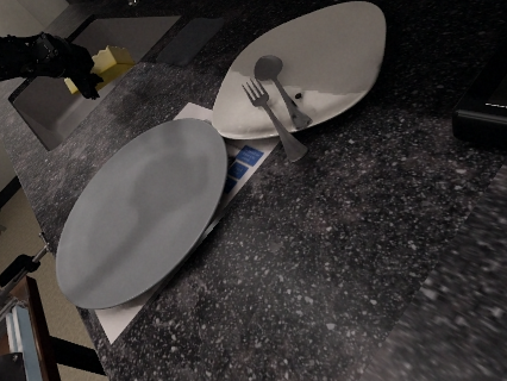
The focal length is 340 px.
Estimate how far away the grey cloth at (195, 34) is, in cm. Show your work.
True size ~ 12.2 cm
Edge pixels: (168, 64), (211, 19)
Size in pixels = sqrt((211 - 168)**2 + (64 - 19)**2) = 62 px
Depth = focal length * true size / size in pixels = 340 * 12.2 / 62 = 66.9 cm
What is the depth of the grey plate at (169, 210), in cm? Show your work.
True size ~ 25.9 cm
Edge pixels: (71, 302), (212, 125)
Size in pixels = sqrt((212 - 71)**2 + (302 - 125)**2) = 226 px
Depth = focal length * true size / size in pixels = 340 * 25.9 / 226 = 39.0 cm
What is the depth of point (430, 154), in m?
0.280
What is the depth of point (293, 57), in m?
0.448
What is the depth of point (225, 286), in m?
0.310
